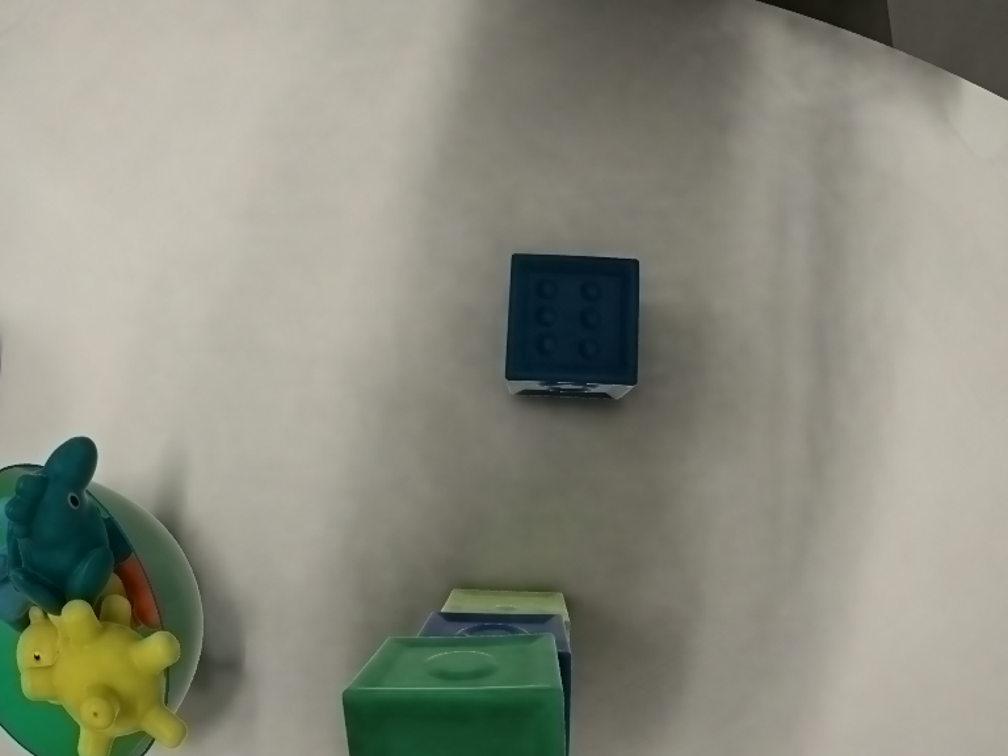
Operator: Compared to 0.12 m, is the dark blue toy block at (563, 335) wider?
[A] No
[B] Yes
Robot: A
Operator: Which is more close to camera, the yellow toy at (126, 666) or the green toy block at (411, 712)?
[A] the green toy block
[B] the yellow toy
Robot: A
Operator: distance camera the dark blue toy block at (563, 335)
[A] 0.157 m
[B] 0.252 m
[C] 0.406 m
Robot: B
